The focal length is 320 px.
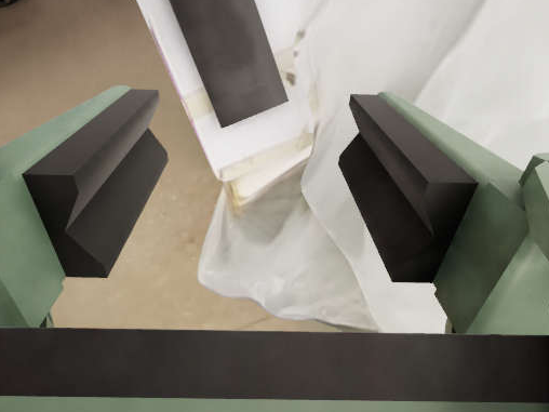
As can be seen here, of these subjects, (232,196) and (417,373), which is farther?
(232,196)

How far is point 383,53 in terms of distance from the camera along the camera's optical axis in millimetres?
131

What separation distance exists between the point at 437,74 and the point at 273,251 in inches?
5.65

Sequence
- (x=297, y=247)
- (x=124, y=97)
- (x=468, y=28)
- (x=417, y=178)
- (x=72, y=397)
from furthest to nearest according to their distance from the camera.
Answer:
(x=297, y=247) > (x=468, y=28) > (x=124, y=97) > (x=417, y=178) > (x=72, y=397)

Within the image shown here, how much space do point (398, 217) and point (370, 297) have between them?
0.116m

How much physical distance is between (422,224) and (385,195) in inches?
0.56

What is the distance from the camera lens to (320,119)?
0.163m

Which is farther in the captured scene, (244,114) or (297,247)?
(297,247)

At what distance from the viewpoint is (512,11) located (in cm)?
9.8

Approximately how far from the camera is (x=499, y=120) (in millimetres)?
112

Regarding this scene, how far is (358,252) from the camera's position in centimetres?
16.0

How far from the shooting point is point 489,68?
0.105 meters

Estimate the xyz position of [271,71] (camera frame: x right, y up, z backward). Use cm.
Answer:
(-0.2, 6.9, -16.8)

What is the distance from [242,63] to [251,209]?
0.095 m

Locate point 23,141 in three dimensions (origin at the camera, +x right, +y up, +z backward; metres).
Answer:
(-0.043, 0.011, -0.053)

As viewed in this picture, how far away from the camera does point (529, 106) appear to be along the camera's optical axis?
0.355 feet

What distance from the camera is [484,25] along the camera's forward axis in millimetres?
102

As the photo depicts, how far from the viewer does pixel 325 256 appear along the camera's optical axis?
7.89 inches

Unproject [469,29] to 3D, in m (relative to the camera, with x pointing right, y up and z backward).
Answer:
(0.060, 0.054, -0.104)

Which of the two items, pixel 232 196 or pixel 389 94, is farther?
pixel 232 196

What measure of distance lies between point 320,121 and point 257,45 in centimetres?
4.9

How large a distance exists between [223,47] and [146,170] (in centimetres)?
10.5

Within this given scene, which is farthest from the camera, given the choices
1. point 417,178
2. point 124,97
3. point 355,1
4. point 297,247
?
point 297,247
